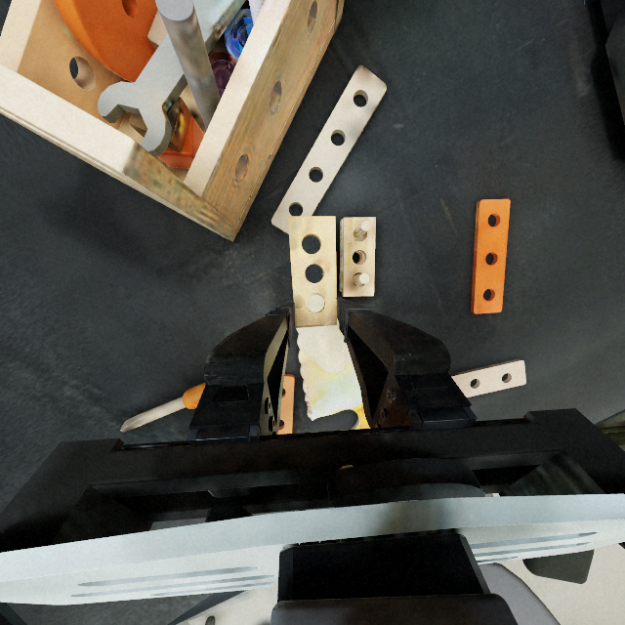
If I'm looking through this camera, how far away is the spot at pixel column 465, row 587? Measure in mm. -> It's roughly 27 mm from the lens.
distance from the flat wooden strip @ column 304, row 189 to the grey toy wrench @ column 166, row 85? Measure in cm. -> Straight line: 10.7 cm.
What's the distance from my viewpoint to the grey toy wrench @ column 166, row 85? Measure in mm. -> Roughly 133 mm from the viewpoint.
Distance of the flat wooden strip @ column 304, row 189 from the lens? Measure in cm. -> About 19.2 cm.
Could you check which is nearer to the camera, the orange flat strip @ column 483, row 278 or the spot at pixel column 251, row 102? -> Pretty sure it's the spot at pixel column 251, row 102.
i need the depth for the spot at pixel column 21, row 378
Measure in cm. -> Somewhere near 20.9 cm.
